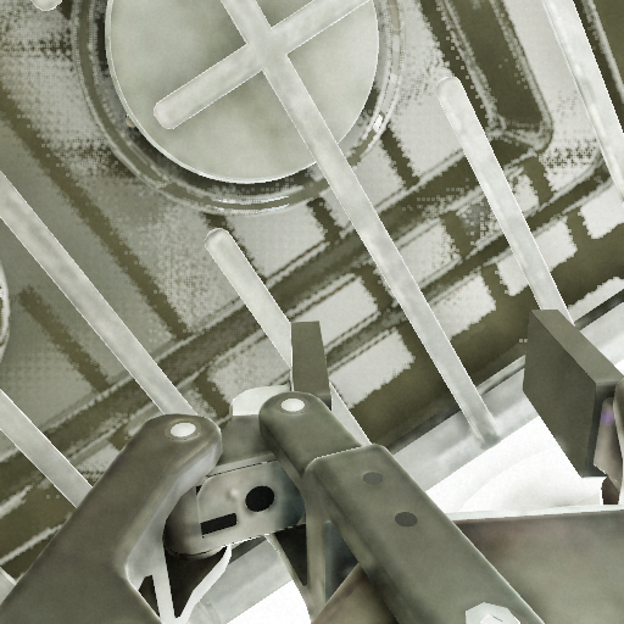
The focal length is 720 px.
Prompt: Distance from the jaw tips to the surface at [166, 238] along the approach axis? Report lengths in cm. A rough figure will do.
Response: Along where the gripper points, the separation between its tips and the surface at [166, 238] is 16 cm.

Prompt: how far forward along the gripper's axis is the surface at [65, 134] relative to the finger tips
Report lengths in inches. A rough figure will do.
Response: Depth-wise, along the approach, the surface at [65, 134] lies in front of the fingers by 6 in.

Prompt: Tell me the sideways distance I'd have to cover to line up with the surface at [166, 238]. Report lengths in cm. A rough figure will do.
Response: To be in line with the surface at [166, 238], the fingertips should slide 8 cm left.

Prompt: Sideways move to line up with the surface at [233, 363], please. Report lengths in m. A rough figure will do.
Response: The lateral move that lines the hand up with the surface at [233, 363] is 0.06 m left.

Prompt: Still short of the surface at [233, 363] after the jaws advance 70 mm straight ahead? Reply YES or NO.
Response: YES

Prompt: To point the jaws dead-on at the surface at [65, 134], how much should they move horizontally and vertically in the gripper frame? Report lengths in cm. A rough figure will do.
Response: The in-plane displacement from the gripper axis to the surface at [65, 134] amounts to 12 cm left and 3 cm up.

